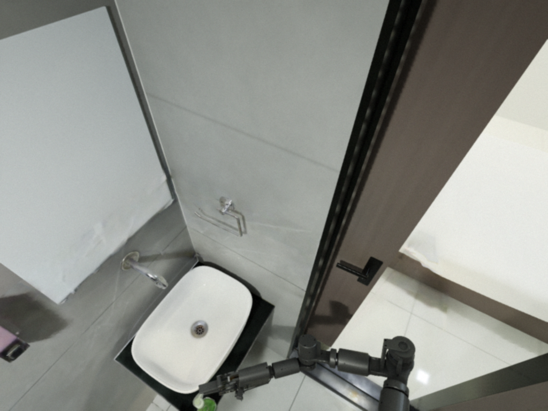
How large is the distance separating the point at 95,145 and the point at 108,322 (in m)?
0.670

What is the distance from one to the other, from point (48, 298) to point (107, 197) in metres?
0.303

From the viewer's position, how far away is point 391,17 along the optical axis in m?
0.400

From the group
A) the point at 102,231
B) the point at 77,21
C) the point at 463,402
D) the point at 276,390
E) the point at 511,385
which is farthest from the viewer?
the point at 276,390

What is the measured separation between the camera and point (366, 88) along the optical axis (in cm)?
48.0

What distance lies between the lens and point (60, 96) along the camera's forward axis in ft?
1.996

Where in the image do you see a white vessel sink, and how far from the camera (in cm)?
[188,346], 120.1 cm

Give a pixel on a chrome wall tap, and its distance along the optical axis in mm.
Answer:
[126, 265], 1012 mm

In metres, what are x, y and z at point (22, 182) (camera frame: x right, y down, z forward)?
(-0.515, -0.046, 0.613)

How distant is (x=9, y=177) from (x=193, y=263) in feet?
3.059

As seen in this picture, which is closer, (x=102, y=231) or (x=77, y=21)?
(x=77, y=21)

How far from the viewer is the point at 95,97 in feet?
2.209

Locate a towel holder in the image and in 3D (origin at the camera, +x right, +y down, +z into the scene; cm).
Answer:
(227, 206), at (-14.6, 0.4, 93.5)

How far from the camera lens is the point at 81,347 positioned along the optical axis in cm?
98.9

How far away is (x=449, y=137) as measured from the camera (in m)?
0.684

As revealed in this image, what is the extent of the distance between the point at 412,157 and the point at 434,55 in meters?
0.246

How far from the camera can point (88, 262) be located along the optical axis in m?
0.857

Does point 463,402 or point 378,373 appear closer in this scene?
point 378,373

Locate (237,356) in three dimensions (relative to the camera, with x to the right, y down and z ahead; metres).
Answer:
(-0.148, 0.611, 1.213)

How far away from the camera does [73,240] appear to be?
2.562 ft
